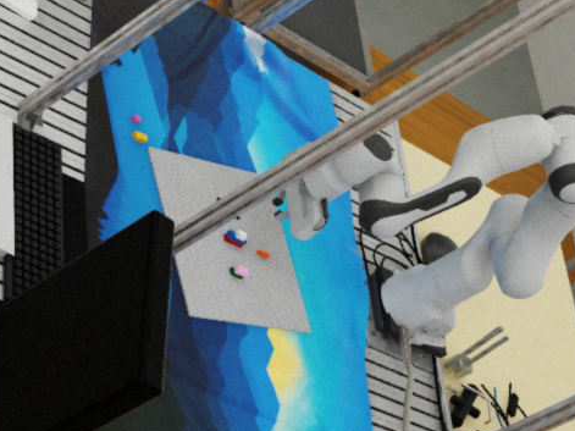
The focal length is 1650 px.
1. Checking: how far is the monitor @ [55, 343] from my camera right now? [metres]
Its depth is about 2.67 m.
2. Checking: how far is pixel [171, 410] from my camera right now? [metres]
Its depth is about 3.10 m.
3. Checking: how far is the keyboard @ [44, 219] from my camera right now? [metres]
Its depth is about 3.05 m.
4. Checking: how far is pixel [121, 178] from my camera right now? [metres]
Its depth is about 3.30 m.
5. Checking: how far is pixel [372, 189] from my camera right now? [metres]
Its depth is about 3.35 m.
